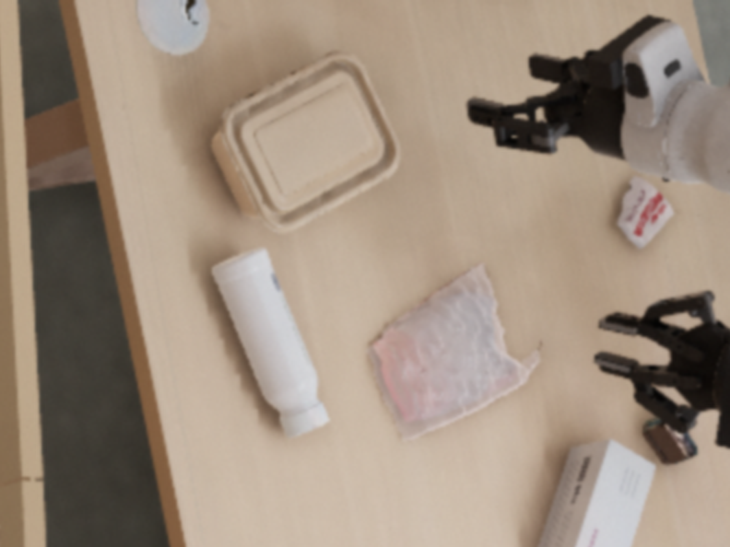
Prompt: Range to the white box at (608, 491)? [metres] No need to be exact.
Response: 4.2 metres.

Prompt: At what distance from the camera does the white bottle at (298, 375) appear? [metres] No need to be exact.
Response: 4.0 metres.

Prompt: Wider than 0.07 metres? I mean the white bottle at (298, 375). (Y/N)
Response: N.

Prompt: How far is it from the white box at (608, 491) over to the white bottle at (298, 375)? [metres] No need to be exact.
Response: 0.4 metres.

